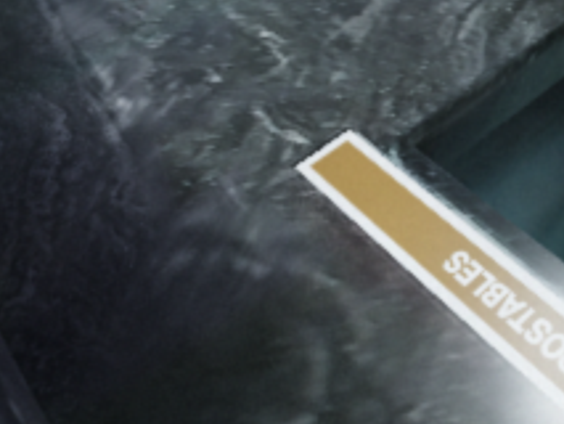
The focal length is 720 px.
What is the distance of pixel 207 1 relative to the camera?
16.44 inches

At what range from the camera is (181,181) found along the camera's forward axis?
33.5 centimetres

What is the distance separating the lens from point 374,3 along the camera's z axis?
0.386 m

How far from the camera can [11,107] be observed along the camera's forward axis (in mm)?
393

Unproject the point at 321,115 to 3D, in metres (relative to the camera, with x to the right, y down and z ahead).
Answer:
(0.021, -0.046, 0.342)

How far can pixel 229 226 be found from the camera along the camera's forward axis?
12.33 inches

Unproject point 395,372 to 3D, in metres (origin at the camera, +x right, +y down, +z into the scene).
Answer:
(0.042, 0.056, 0.255)

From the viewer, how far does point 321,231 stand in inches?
11.82

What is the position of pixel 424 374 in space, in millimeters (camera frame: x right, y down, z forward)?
(51, 57, 252)

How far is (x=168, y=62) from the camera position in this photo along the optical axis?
39.0 cm

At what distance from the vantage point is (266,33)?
389 mm

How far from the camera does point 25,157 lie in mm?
367
